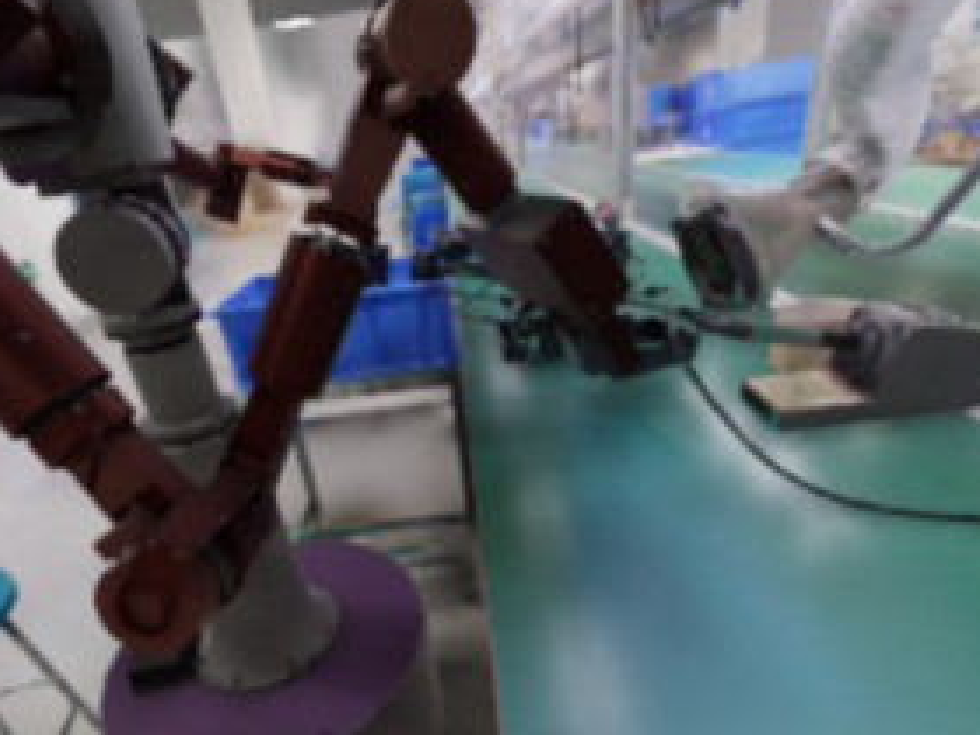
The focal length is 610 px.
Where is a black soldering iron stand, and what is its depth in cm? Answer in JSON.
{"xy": [950, 362], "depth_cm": 46.8}
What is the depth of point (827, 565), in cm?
35.6
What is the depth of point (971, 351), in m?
0.464
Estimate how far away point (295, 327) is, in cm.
41.6
